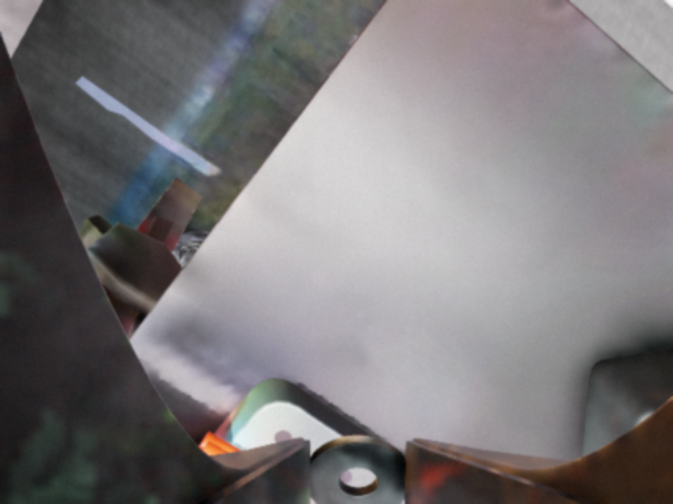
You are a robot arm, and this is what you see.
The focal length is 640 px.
the surface at 567,93 depth (cm):
18.5
distance from the surface at 529,26 to the surface at 112,114 (cm):
94.1
nearest pick (the surface at 112,114, the surface at 529,26):
surface at 529,26
the surface at 586,171 depth estimate (cm):
19.4
